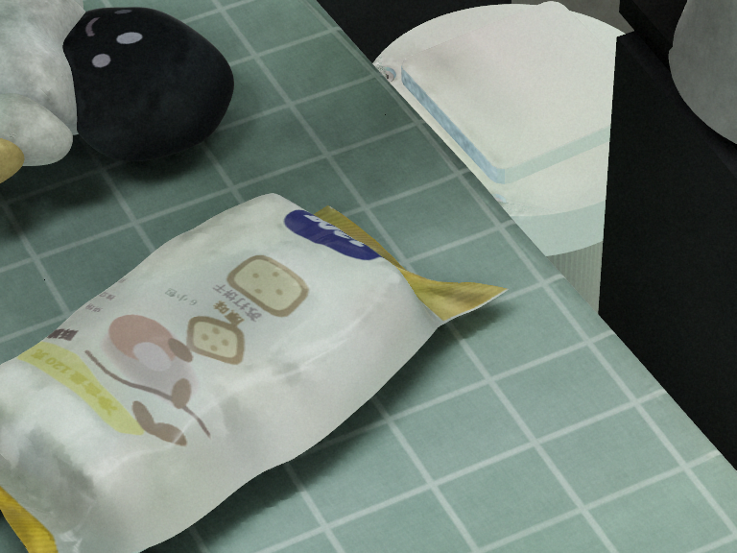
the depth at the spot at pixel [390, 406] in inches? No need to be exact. 41
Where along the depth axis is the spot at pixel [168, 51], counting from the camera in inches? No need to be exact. 44
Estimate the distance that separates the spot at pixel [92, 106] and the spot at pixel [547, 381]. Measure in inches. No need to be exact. 9
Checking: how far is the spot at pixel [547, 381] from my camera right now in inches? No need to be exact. 41
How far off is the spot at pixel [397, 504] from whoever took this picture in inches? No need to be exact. 39
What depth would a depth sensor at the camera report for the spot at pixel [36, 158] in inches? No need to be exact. 43
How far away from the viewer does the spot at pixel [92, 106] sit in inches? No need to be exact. 43
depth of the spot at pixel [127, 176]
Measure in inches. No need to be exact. 45
